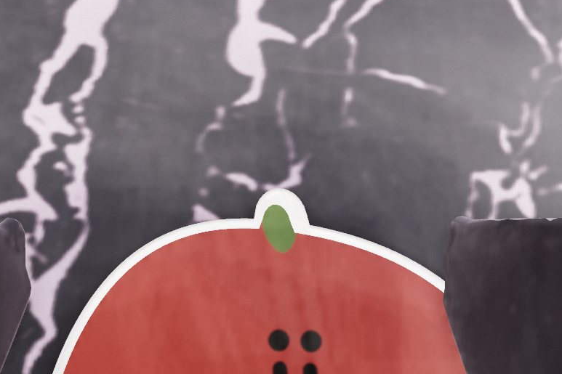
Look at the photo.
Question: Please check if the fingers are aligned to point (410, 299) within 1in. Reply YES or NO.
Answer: NO.

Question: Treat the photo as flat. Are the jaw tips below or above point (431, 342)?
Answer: Above.

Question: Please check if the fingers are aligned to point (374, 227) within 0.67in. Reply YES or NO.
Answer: NO.

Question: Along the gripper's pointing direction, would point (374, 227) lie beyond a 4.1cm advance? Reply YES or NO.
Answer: NO.

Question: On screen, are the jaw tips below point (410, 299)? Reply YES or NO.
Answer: NO.

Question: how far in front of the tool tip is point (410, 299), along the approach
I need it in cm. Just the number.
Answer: 1.2

